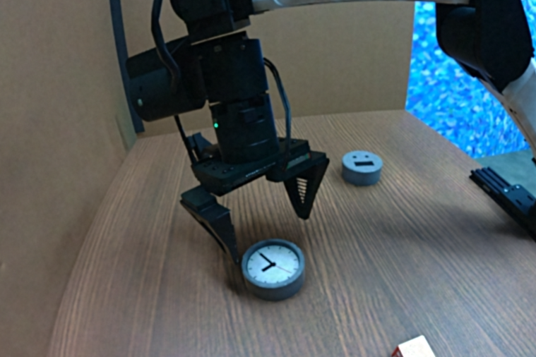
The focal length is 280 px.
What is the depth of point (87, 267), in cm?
33.2
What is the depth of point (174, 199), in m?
0.479
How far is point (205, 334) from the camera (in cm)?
27.1
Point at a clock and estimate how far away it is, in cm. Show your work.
Position in the image: (279, 271)
Edge pixels: (241, 270), (304, 270)
Size in the image = 304 - 241 = 63 px
Actual size ≈ 7.3 cm
Distance = focal length * actual size / size in the image = 280 * 7.3 / 63 = 32.4 cm
